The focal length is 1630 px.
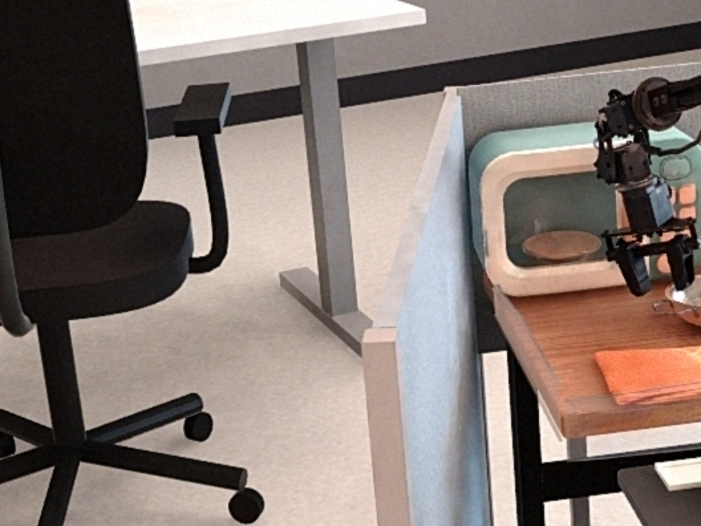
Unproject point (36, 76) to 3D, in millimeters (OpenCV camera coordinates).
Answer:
(-444, -264, 2333)

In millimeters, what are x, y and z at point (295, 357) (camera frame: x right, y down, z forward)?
(-115, 198, 3424)

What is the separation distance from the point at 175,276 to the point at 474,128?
3.138 feet

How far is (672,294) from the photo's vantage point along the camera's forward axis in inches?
61.67

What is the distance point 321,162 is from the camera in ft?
11.278

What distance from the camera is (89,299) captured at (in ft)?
8.137

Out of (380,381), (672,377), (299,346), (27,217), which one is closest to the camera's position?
(380,381)

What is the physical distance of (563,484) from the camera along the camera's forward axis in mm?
1787

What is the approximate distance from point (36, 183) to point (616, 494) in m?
1.072

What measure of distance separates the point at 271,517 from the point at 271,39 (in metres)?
0.861

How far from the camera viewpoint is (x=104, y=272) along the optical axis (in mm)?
2516

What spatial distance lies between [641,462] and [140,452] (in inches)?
46.56

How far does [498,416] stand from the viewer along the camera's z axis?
304.8 cm

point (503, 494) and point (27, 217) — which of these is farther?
point (503, 494)

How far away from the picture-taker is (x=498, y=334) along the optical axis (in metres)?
1.789

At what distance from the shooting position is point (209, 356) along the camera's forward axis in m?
3.476

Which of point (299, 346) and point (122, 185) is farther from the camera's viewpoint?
point (299, 346)
